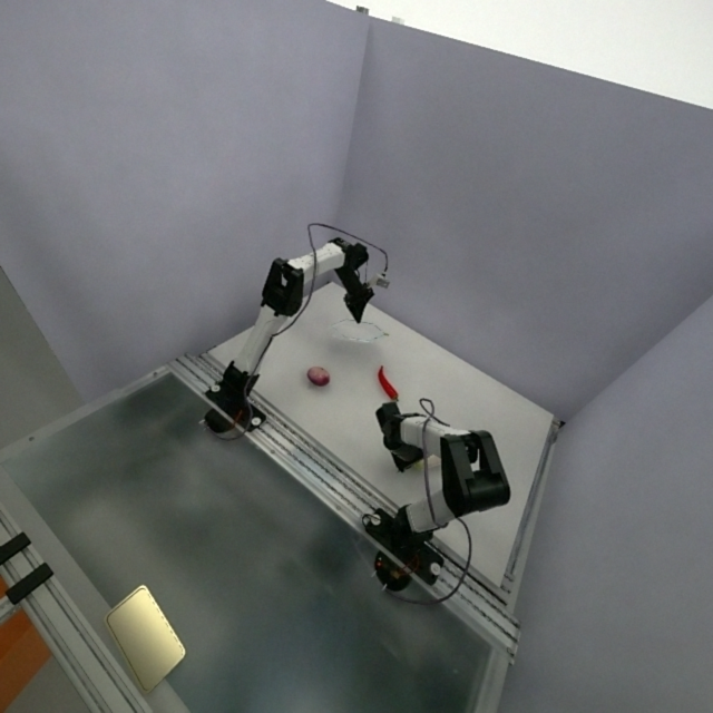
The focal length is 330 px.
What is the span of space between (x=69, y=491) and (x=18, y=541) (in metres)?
0.115

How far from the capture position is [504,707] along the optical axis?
663mm

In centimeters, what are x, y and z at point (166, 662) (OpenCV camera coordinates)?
(-34.9, 56.2, 60.9)

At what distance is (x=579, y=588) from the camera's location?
66.9cm

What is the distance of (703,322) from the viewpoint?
0.836m

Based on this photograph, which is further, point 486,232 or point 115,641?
point 486,232

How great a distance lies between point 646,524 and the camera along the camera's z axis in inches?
24.02

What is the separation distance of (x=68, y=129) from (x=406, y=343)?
1144mm

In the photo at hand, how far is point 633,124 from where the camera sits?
2.638 ft

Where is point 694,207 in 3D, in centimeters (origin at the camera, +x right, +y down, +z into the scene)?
(83.1, -36.6, 81.4)

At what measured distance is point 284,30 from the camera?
2.683ft

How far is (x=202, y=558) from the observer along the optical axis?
2.405ft

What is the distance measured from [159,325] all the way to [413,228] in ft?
3.067

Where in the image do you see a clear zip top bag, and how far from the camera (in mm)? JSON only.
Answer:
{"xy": [351, 329], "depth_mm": 1299}

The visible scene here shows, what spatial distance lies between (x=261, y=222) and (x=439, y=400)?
87.4 cm

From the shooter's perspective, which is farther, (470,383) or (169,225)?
(470,383)

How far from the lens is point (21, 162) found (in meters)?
0.576

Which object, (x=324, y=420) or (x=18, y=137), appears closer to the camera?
(x=18, y=137)
